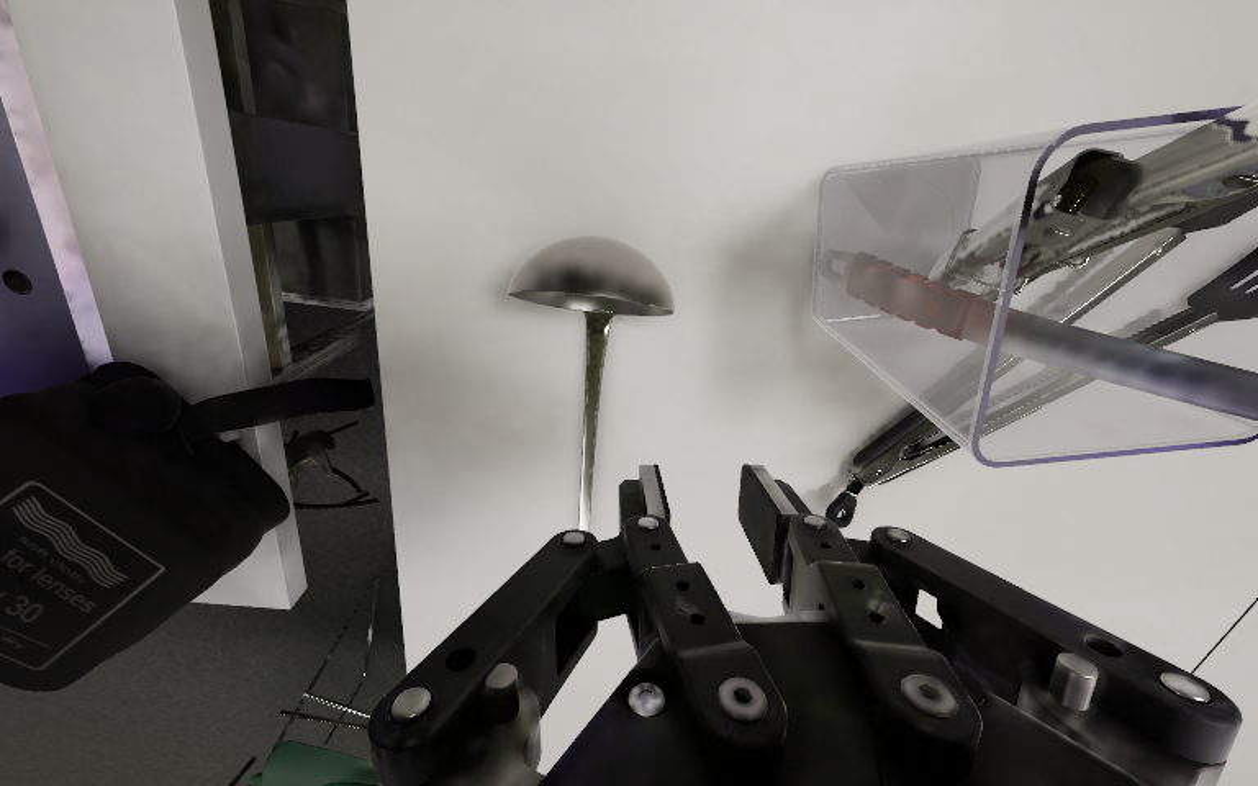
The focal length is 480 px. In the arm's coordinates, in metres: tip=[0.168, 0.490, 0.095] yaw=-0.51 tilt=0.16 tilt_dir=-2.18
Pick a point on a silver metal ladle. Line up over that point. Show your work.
Silver metal ladle: pixel (610, 290)
Spot straight below the gripper: (660, 344)
Error right in the image ≈ -0.031 m
Error up in the image ≈ 0.054 m
Image right, in the arm's axes = (cos(yaw), sin(yaw)) = (cos(-0.51), sin(-0.51)) = (0.873, -0.488)
Image up, in the arm's axes = (-sin(yaw), cos(yaw)) = (0.488, 0.873)
Move = error right · image right + error up · image up = -0.031 · (0.873, -0.488) + 0.054 · (0.488, 0.873) = (-0.001, 0.062) m
Goal = tip + move = (0.168, 0.490) + (-0.001, 0.062) = (0.167, 0.552) m
Length of the move = √((-0.001)² + 0.062²) = 0.062 m
Lined up to begin with (within 0.02 m)? 0.062 ≥ 0.02, so no
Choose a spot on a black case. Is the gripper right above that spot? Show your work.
Black case: pixel (87, 490)
Spot straight below the gripper: (660, 344)
Error right in the image ≈ -0.305 m
Error up in the image ≈ -0.050 m
Image right, in the arm's axes = (cos(yaw), sin(yaw)) = (cos(-0.51), sin(-0.51)) = (0.873, -0.488)
Image up, in the arm's axes = (-sin(yaw), cos(yaw)) = (0.488, 0.873)
Move = error right · image right + error up · image up = -0.305 · (0.873, -0.488) + (-0.050) · (0.488, 0.873) = (-0.291, 0.105) m
Goal = tip + move = (0.168, 0.490) + (-0.291, 0.105) = (-0.123, 0.595) m
Length of the move = √((-0.291)² + 0.105²) = 0.309 m
Lined up (within 0.02 m)? 0.309 ≥ 0.02, so no
